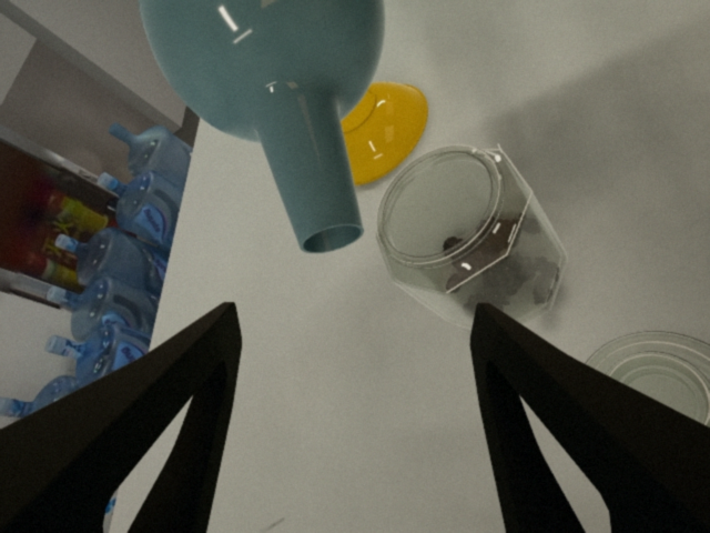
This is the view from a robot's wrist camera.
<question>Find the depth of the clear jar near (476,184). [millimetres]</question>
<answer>378</answer>
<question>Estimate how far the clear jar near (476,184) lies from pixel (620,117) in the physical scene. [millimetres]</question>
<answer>144</answer>
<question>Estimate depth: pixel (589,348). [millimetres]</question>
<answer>334</answer>
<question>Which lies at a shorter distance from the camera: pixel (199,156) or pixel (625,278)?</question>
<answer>pixel (625,278)</answer>
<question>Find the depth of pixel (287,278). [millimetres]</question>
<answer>567</answer>
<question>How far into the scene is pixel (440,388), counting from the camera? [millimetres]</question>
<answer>389</answer>
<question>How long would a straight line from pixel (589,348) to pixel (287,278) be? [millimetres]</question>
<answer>349</answer>
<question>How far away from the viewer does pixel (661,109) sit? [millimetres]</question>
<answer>376</answer>
